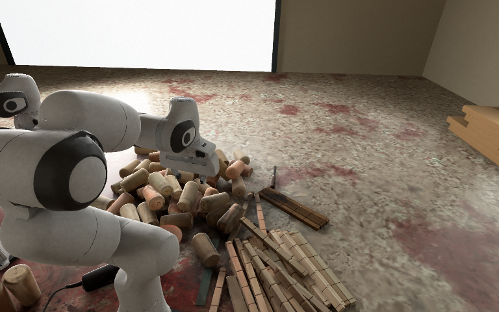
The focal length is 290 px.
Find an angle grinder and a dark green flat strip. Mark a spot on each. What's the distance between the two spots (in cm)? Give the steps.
Angle grinder: pixel (101, 281), depth ≈ 94.8 cm
Dark green flat strip: pixel (202, 294), depth ≈ 96.1 cm
Gap in the image plane ≈ 33.2 cm
Depth gap = 96.1 - 94.8 = 1.3 cm
Distance = √(gap in the image plane² + depth gap²) = √(33.2² + 1.3²) = 33.2 cm
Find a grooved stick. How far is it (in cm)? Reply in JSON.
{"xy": [316, 289], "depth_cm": 94.8}
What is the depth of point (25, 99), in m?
1.01
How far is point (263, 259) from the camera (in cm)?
104.7
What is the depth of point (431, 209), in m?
1.37
